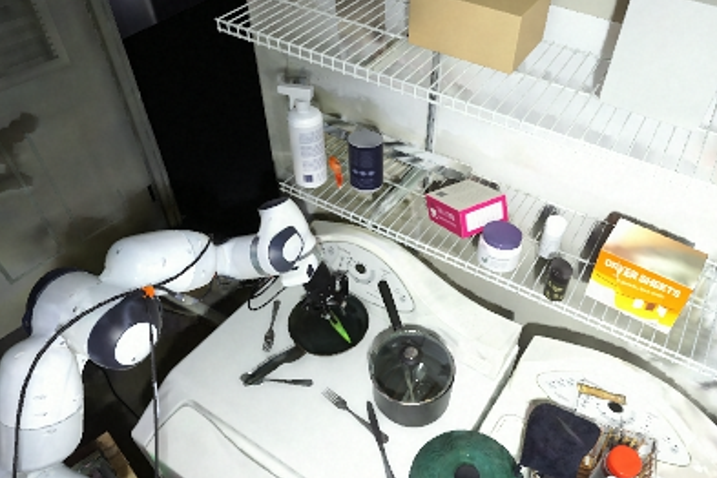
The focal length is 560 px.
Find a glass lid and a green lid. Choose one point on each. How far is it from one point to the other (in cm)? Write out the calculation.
Glass lid: at (409, 376), depth ≈ 120.9 cm
Green lid: at (469, 467), depth ≈ 117.1 cm
Difference across the image ≈ 22.0 cm
Depth difference = 120.9 - 117.1 = 3.8 cm
Distance = sqrt(difference across the image^2 + depth difference^2) = sqrt(22.0^2 + 3.8^2) = 22.3 cm
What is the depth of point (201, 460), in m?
1.255
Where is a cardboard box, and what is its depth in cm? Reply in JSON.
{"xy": [511, 30], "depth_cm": 98.5}
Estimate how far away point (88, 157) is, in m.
2.139
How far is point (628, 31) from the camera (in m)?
0.892
